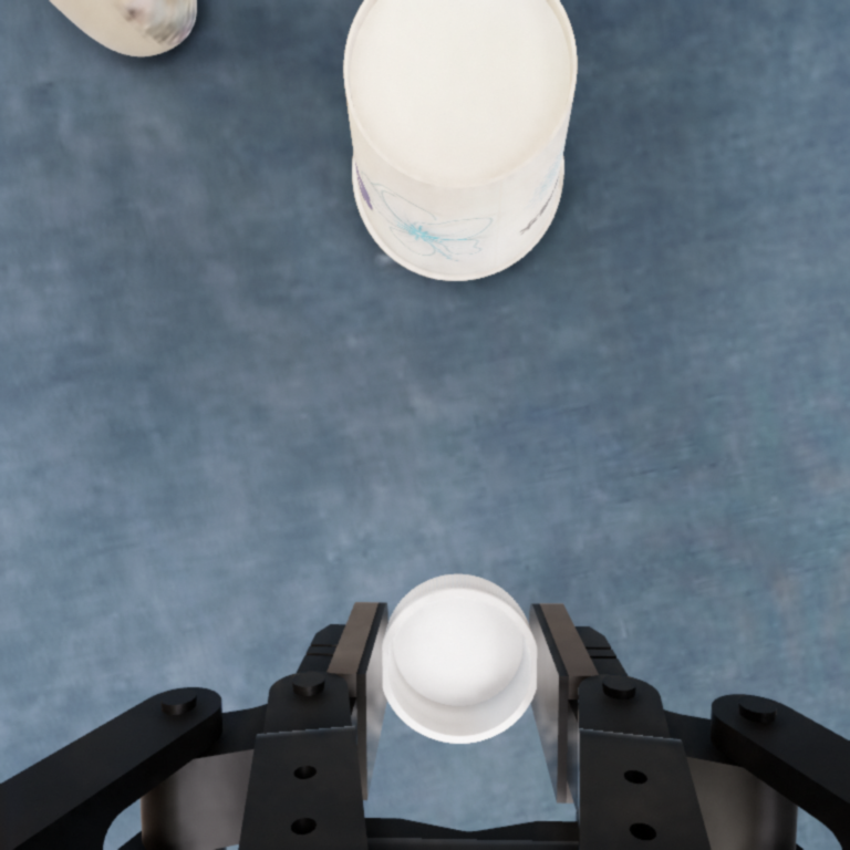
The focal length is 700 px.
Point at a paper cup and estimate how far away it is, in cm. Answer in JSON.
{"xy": [481, 128], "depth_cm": 16.4}
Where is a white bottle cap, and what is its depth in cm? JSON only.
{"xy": [431, 666], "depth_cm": 15.2}
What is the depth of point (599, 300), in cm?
24.5
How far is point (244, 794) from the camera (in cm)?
10.0
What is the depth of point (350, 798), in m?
0.073
